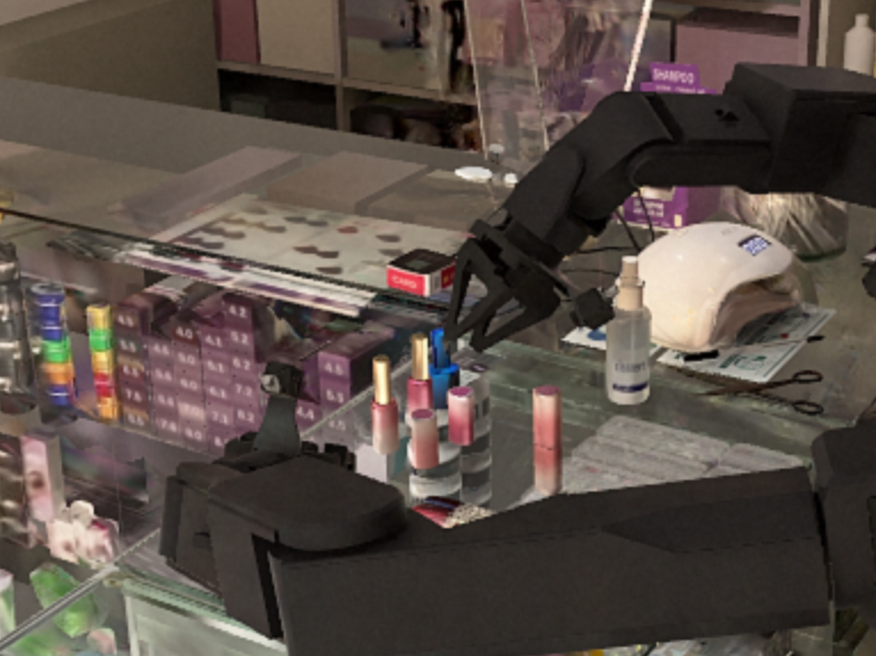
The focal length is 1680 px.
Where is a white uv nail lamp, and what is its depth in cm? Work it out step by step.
Position in the image: (712, 280)
Edge pixels: (712, 222), (738, 333)
Span in pixels = √((738 - 712)² + (333 - 222)²) = 114 px
Real span ≈ 12.5 cm
Distance = focal length · real span / span in pixels = 1680 · 12.5 / 114 = 184.2 cm
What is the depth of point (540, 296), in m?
1.483
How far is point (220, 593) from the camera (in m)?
1.192
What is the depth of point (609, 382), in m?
1.678
